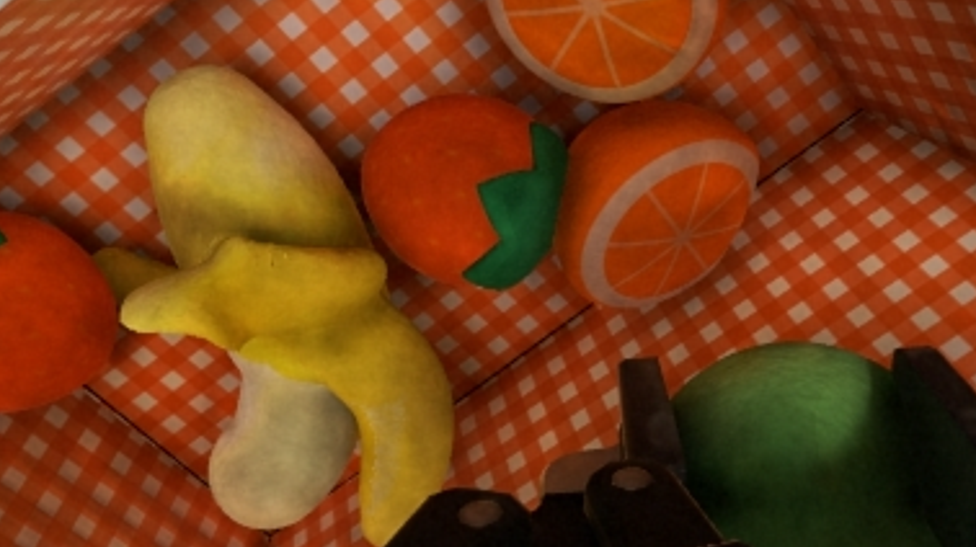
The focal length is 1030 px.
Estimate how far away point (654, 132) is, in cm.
23.4
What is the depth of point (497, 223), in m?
0.227
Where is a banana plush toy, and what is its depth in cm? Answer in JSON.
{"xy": [293, 300], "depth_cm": 22.0}
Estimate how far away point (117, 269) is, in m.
0.253
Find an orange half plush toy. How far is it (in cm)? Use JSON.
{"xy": [618, 207], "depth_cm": 23.4}
